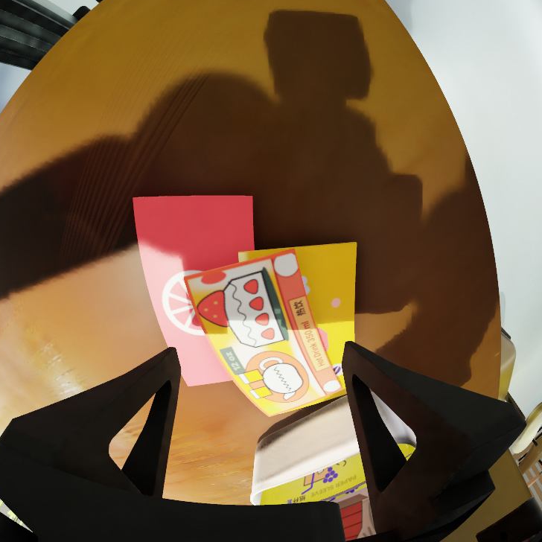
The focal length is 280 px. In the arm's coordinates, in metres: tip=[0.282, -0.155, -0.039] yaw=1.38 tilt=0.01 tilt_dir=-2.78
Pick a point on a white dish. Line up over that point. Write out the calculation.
White dish: at (287, 450)
Going straight down, the gripper lands at: (260, 319)
Gap right in the image ≈ 0.015 m
Gap up in the image ≈ -0.099 m
Image right, in the arm's axes = (cos(yaw), sin(yaw)) = (cos(1.38), sin(1.38)) = (0.190, 0.982)
Image up, in the arm's axes = (-sin(yaw), cos(yaw)) = (-0.982, 0.190)
Move = gap right · image right + gap up · image up = 0.015 · (0.190, 0.982) + (-0.099) · (-0.982, 0.190) = (0.100, -0.004) m
New position = tip + move = (0.282, -0.155) + (0.100, -0.004) = (0.382, -0.159) m
Length of the move = √(0.100² + (-0.004)²) = 0.100 m
Lined up to begin with (within 0.02 m)? 0.100 ≥ 0.02, so no
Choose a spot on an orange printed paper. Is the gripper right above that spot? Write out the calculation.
Orange printed paper: at (290, 354)
Going straight down, the gripper lands at: (260, 319)
Gap right in the image ≈ 0.016 m
Gap up in the image ≈ -0.024 m
Image right, in the arm's axes = (cos(yaw), sin(yaw)) = (cos(1.38), sin(1.38)) = (0.190, 0.982)
Image up, in the arm's axes = (-sin(yaw), cos(yaw)) = (-0.982, 0.190)
Move = gap right · image right + gap up · image up = 0.016 · (0.190, 0.982) + (-0.024) · (-0.982, 0.190) = (0.027, 0.011) m
New position = tip + move = (0.282, -0.155) + (0.027, 0.011) = (0.309, -0.144) m
Length of the move = √(0.027² + 0.011²) = 0.029 m
Lined up (within 0.02 m)? 0.029 ≥ 0.02, so no
